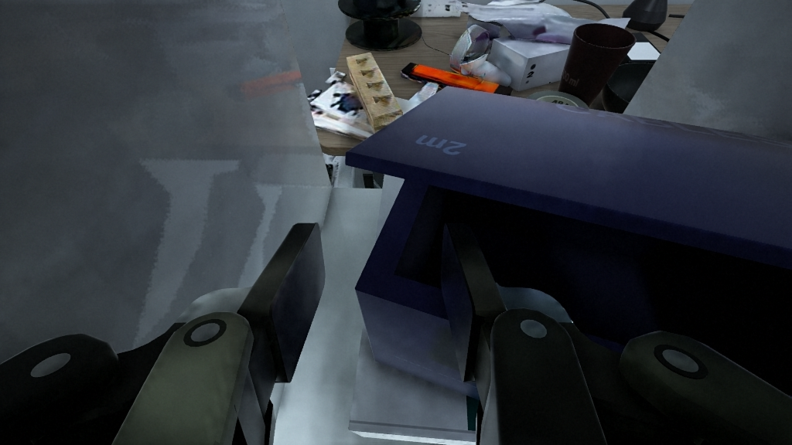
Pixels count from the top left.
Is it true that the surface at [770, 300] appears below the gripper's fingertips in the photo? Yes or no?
Yes.
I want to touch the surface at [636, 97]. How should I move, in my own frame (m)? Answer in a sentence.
For the tool tip to get to the surface at [636, 97], move it 0.21 m to the right, 0.03 m up and 0.20 m forward.
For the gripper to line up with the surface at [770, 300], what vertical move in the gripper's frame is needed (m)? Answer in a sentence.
The end-effector-frame vertical offset from the gripper line to the surface at [770, 300] comes out to 0.04 m down.
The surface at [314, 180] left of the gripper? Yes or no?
yes
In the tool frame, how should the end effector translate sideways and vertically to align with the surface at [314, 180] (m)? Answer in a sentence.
The alignment correction needed for the surface at [314, 180] in the gripper's own frame is 0.08 m to the left and 0.05 m down.
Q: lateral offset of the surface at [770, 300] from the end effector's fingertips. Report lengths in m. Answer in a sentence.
The side offset from the fingertips to the surface at [770, 300] works out to 0.17 m to the right.
